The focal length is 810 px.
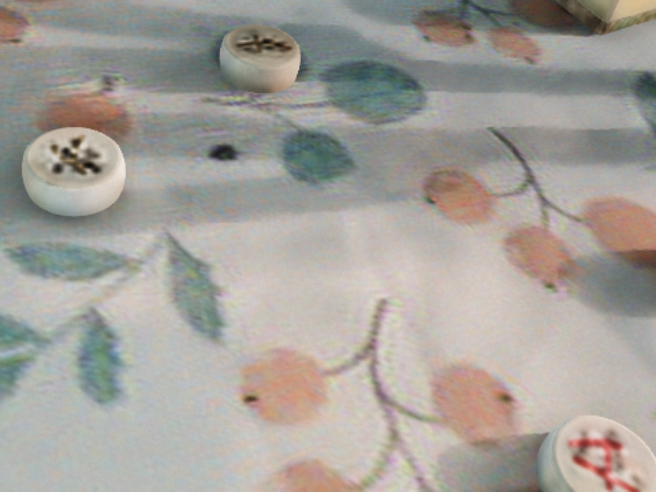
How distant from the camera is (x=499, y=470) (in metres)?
0.167

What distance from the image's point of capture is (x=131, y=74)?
242 mm

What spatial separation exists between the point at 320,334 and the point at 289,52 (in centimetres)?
10.0

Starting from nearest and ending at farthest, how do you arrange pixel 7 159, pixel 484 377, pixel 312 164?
pixel 484 377, pixel 7 159, pixel 312 164

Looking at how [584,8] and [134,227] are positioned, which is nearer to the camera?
[134,227]

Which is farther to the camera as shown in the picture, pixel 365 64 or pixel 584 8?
pixel 584 8

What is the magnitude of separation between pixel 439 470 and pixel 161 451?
56mm

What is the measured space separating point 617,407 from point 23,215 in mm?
147

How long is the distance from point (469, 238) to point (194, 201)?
74mm

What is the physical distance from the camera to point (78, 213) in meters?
0.196

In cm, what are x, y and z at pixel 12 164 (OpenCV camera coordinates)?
(-8.1, -2.1, 20.7)

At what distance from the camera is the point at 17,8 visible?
0.256 meters

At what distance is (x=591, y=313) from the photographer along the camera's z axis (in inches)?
8.03

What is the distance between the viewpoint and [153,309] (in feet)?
0.599

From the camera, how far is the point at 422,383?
0.591 ft

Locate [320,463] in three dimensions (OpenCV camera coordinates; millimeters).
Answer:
(-2, 44, 161)

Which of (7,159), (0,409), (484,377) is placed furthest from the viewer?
(7,159)

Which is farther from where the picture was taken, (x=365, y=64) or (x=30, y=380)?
(x=365, y=64)

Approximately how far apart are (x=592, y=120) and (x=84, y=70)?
0.162 metres

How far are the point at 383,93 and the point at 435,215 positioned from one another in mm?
55

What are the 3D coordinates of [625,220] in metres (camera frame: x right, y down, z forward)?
(0.085, -0.007, 0.233)

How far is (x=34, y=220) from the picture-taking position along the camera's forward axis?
0.195 metres

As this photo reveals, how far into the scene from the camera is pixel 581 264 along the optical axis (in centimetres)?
21.7
